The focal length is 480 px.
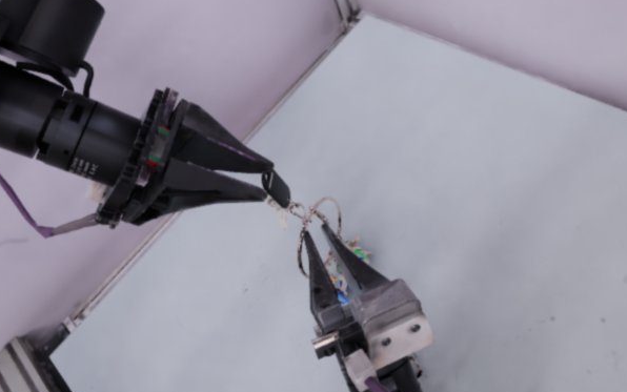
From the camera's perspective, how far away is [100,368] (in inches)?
25.55

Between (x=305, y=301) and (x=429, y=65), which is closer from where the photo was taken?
(x=305, y=301)

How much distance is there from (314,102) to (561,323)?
0.455m

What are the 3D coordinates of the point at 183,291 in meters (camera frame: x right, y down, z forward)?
(-0.174, 0.128, 0.662)

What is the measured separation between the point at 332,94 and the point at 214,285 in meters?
0.332

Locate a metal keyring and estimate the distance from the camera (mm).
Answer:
(320,215), 465 mm

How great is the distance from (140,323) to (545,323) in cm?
50.2

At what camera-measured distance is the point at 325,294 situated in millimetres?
396

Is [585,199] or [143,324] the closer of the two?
[585,199]

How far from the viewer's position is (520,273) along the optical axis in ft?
1.729

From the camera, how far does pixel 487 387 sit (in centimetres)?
48.7

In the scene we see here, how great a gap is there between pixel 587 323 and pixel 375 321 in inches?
11.79

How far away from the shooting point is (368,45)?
766 millimetres

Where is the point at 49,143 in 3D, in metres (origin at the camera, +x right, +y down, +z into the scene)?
(-0.180, -0.036, 0.340)

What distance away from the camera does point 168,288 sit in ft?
2.207

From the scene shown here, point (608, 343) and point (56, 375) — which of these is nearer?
point (608, 343)

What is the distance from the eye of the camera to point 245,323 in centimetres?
61.0

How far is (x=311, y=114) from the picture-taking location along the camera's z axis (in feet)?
2.418
